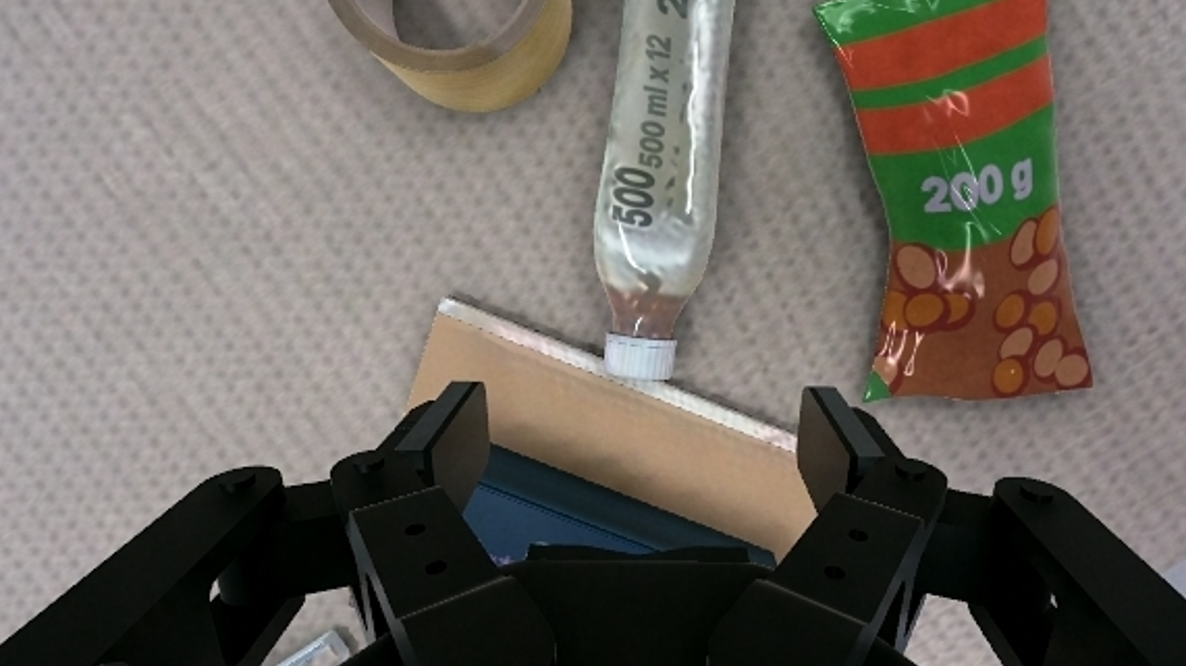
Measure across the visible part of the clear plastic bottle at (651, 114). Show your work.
Physical size ≈ 4.5 cm
Edge pixels: (611, 110), (722, 123)
Size in the image = √((722 − 611)² + (123 − 110)²) = 112 px
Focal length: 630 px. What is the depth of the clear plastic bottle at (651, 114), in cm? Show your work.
Distance from the camera = focal length × physical size / size in the image = 630 × 4.5 / 112 = 25.3 cm
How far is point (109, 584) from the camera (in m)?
0.077
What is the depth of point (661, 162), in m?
0.247
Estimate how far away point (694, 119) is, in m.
0.246
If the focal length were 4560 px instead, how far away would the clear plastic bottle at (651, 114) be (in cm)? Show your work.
Distance from the camera = focal length × physical size / size in the image = 4560 × 4.5 / 112 = 183.2 cm
